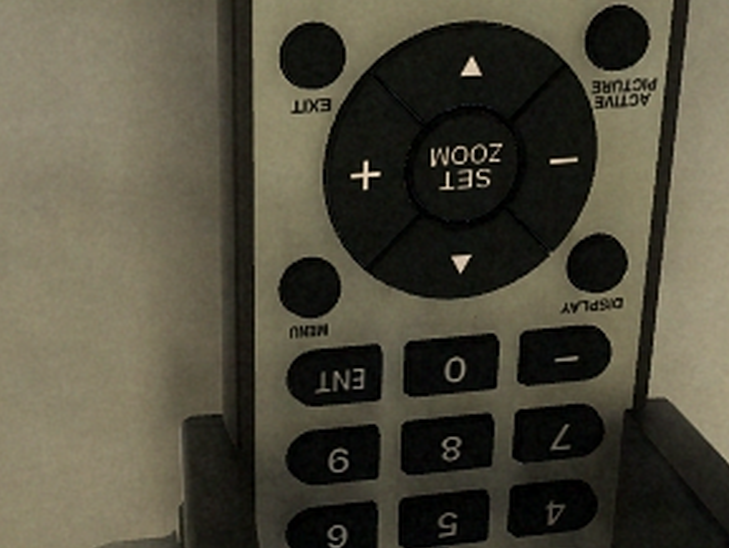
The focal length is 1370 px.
Query: Please identify which of the surface at (1, 167) and the surface at (235, 147) is nearest the camera.
Options: the surface at (235, 147) | the surface at (1, 167)
Result: the surface at (235, 147)
Query: Estimate, in the real 3D scene, the distance from the surface at (445, 185) to the surface at (175, 438).
Options: 11.2 inches | 5.4 inches | 2.6 inches
Result: 2.6 inches
Query: Which of the surface at (175, 438) or the surface at (435, 94) is the shorter distance from the camera?
Options: the surface at (175, 438) | the surface at (435, 94)
Result: the surface at (435, 94)
Query: I want to know how far the surface at (536, 170) is from the camera.
Options: 26.4 inches | 6.0 inches | 12.5 inches
Result: 6.0 inches
Query: what depth is the surface at (248, 334) at
Options: 5.9 inches | 9.0 inches
Result: 5.9 inches
Query: How distant is the surface at (1, 167) from the surface at (235, 147)?
Options: 0.2 inches | 0.9 inches | 0.4 inches | 1.9 inches
Result: 1.9 inches
Query: What is the distance between the camera and the surface at (445, 185)?
Options: 8.3 inches | 5.9 inches
Result: 5.9 inches
